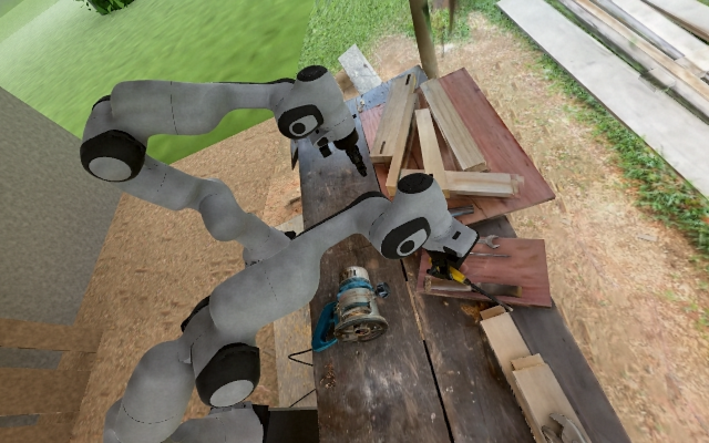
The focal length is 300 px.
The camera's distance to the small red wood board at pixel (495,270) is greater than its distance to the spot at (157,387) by 36 cm.
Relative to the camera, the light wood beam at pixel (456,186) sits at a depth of 100 cm.
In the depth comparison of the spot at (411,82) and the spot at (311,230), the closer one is the spot at (311,230).
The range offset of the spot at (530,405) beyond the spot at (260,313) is 18 cm.
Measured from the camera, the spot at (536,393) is 68 cm away.
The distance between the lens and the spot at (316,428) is 114 cm.
